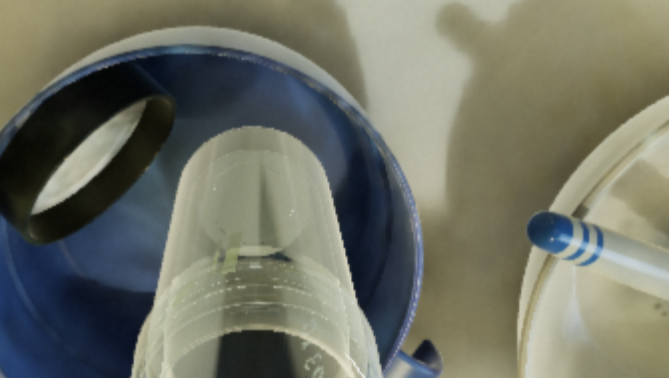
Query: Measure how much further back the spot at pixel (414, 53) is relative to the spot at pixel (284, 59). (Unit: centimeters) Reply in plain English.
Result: Taking the spot at pixel (284, 59) as the reference, the spot at pixel (414, 53) is farther away by 4.7 centimeters.
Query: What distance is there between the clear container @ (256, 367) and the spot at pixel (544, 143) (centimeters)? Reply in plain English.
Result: In the real scene, the clear container @ (256, 367) and the spot at pixel (544, 143) are separated by 10.6 centimeters, point to point.
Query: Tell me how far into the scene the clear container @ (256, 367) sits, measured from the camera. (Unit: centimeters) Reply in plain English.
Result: In camera coordinates, the clear container @ (256, 367) has a depth of 20.2 centimeters.
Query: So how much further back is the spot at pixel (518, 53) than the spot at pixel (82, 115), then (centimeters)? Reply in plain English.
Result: Subtracting the depth of the spot at pixel (82, 115) from that of the spot at pixel (518, 53) gives 5.3 centimeters.
